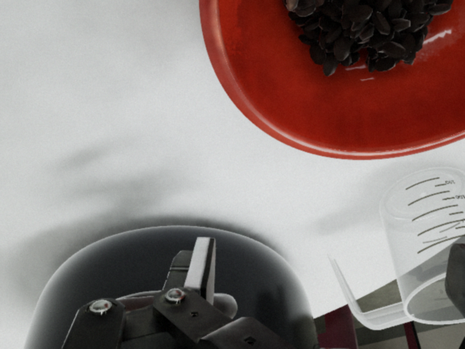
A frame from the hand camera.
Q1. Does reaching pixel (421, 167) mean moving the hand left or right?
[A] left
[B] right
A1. B

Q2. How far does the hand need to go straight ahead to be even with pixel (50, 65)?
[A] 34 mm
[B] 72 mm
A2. B

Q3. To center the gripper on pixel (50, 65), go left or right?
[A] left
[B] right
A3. A

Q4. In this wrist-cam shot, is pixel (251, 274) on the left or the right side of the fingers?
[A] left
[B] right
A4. A

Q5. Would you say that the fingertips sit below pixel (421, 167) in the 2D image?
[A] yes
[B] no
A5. A

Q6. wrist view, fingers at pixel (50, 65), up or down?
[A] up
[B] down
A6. A

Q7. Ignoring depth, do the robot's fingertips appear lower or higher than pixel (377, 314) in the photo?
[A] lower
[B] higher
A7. B

